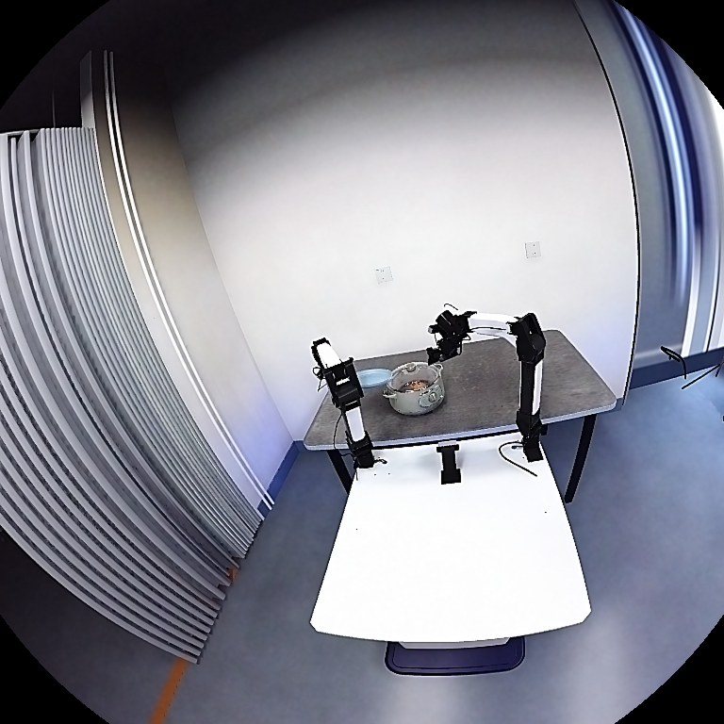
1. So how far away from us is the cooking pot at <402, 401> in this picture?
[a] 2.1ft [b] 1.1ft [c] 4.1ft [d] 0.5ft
[c]
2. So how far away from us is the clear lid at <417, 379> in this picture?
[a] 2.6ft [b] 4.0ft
[b]
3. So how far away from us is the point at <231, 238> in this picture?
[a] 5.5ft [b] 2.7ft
[a]
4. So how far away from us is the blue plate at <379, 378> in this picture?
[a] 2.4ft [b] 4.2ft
[b]
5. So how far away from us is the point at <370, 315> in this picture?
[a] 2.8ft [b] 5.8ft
[b]
